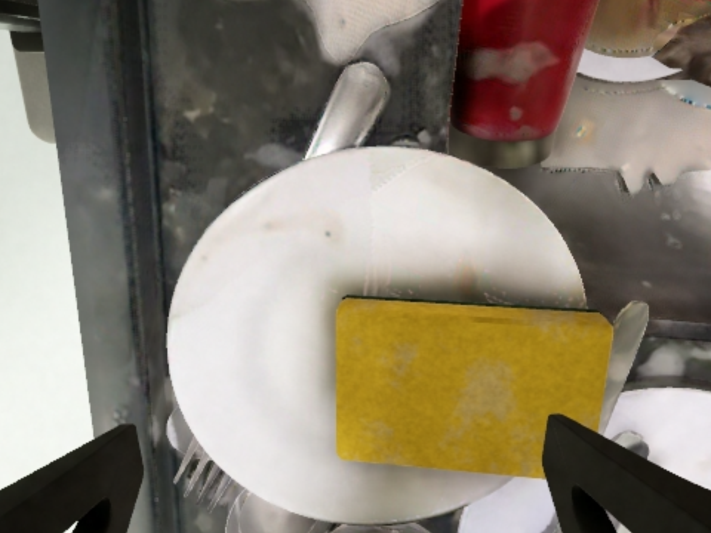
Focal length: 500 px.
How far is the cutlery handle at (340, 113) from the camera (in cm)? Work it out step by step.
Actual span ≈ 2.0 cm
Opposite edges: (324, 105), (369, 127)
Span in the image = √((369 - 324)² + (127 - 105)²) = 50 px
Depth = focal length · actual span / span in the image = 500 · 2.0 / 50 = 20.0 cm
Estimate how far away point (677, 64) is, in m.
0.331
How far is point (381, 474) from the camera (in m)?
0.245
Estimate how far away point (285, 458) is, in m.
0.239
